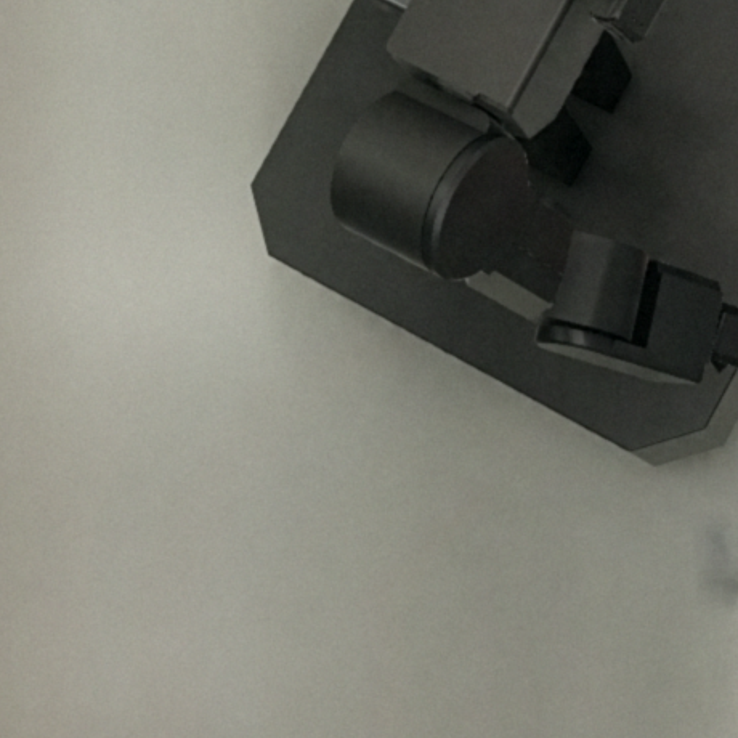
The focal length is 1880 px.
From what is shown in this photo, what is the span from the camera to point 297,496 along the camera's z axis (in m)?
2.40

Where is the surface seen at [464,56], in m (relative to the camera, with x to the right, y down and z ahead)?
(0.071, -0.234, 1.404)

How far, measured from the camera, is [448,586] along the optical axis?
2.33 meters

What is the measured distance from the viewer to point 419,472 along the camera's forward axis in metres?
2.36

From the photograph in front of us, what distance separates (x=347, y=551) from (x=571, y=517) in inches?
11.35

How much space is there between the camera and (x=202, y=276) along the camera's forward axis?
247.8cm

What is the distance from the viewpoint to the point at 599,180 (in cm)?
209.8

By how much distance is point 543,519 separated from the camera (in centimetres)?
231.1

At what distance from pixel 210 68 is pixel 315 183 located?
0.40m

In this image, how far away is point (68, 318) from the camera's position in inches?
99.35

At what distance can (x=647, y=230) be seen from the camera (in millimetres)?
2075

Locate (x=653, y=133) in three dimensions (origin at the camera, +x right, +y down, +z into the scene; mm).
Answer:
(319, -263, 2088)

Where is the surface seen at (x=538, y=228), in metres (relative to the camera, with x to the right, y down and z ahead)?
(0.140, -0.116, 1.550)

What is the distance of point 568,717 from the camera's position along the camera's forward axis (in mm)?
2270
